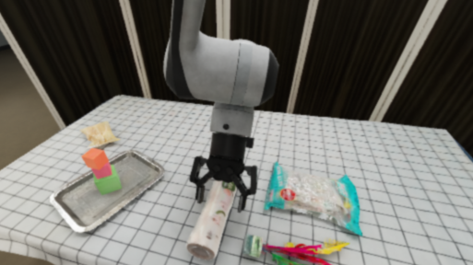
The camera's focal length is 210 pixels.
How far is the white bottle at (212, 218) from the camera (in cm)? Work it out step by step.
Physical size ~ 5.5 cm
Endpoints: (200, 214), (224, 222)
Apparent size = sqrt((224 - 200)**2 + (222 - 214)**2) = 25 px
Depth = focal length * physical size / apparent size = 210 * 5.5 / 25 = 46.2 cm
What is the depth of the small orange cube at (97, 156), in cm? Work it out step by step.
Physical size ~ 5.5 cm
Endpoints: (86, 165), (104, 151)
Apparent size = sqrt((104 - 86)**2 + (165 - 151)**2) = 23 px
Depth = focal length * physical size / apparent size = 210 * 5.5 / 23 = 50.2 cm
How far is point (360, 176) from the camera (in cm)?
59.7
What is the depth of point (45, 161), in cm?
66.8
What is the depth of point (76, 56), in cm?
108.1
